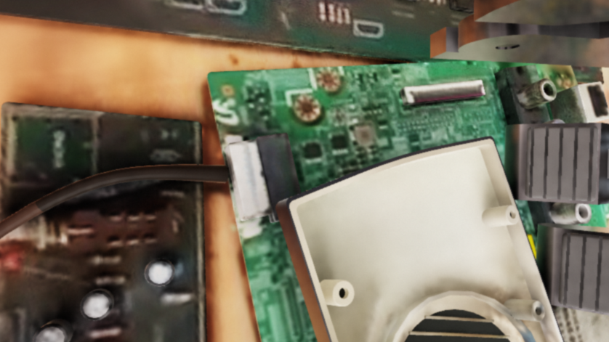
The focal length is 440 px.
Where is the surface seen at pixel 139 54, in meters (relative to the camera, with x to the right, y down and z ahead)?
(-0.048, -0.034, 0.130)

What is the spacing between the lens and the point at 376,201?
0.389 ft

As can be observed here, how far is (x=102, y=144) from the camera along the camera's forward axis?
11.8cm

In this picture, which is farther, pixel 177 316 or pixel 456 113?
pixel 456 113

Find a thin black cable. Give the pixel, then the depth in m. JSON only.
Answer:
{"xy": [195, 174], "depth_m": 0.116}

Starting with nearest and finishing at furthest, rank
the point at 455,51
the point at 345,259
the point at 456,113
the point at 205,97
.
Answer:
1. the point at 455,51
2. the point at 345,259
3. the point at 205,97
4. the point at 456,113

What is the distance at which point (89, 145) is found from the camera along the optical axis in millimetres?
116

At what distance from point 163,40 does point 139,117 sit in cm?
2.7

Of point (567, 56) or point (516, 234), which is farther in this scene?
point (516, 234)

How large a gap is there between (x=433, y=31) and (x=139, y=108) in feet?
0.363

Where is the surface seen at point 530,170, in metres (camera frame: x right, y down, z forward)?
(0.066, 0.000, 0.125)

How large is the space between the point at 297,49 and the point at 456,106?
0.206ft

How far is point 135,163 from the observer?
120mm

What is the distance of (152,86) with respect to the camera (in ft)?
0.426

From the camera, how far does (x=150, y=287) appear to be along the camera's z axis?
0.115 metres

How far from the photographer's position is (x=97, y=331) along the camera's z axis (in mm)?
108

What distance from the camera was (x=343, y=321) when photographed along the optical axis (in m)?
0.103

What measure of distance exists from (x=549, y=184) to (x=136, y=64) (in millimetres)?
123
